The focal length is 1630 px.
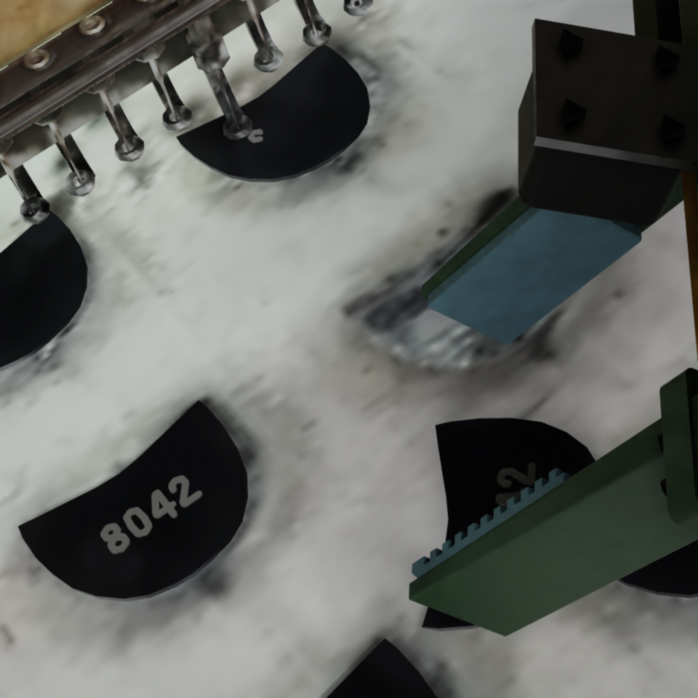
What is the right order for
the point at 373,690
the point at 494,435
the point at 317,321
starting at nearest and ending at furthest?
1. the point at 373,690
2. the point at 494,435
3. the point at 317,321

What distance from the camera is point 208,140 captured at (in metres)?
0.46

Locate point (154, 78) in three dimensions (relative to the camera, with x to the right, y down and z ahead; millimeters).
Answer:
(-50, -70, 420)

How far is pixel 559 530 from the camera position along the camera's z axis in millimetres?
288

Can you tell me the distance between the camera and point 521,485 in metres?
0.36

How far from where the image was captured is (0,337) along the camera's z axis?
428 mm

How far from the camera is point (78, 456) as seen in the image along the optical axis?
401 millimetres

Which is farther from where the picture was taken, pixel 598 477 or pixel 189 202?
pixel 189 202

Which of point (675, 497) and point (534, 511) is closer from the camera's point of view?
point (675, 497)

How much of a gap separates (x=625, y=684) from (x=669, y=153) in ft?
0.41

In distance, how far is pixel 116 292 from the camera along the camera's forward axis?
432mm

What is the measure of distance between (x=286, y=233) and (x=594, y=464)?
17.0 centimetres

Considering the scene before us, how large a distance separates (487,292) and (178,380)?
0.09 metres

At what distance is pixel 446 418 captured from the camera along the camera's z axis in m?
0.38

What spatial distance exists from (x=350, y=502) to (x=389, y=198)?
94 mm

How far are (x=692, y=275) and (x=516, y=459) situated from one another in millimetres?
108

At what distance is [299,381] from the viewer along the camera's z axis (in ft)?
1.31

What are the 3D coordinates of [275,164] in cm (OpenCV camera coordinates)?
(-2.0, -5.0, 44.6)

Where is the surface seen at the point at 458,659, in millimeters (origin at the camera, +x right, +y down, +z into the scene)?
(23, 65, 344)

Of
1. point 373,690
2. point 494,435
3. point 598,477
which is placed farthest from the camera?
point 494,435

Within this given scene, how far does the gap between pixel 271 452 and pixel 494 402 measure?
0.178ft

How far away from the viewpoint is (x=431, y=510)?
36.8 cm

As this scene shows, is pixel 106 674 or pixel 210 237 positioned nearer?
pixel 106 674
